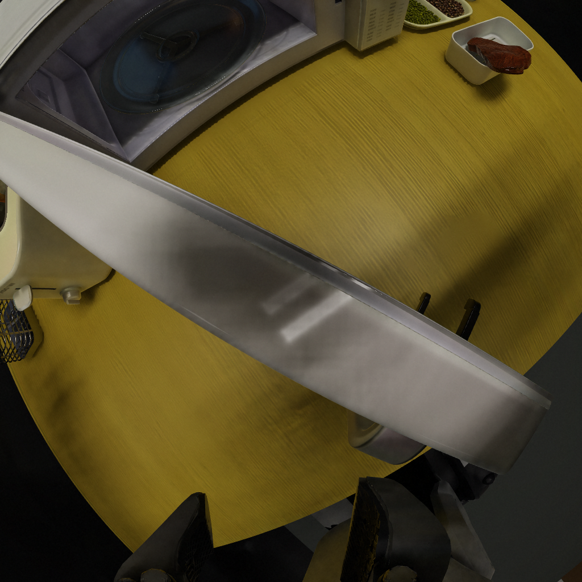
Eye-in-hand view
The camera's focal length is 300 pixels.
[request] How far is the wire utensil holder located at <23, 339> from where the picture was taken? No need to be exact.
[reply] roughly 0.38 meters
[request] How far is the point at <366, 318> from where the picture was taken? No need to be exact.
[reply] roughly 0.07 meters
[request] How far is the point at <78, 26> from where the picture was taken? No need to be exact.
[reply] roughly 0.11 meters
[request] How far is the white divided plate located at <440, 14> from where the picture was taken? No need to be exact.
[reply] roughly 0.28 meters
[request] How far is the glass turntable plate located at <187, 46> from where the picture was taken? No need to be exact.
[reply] roughly 0.28 meters
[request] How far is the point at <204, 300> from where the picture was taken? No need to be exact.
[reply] roughly 0.08 meters
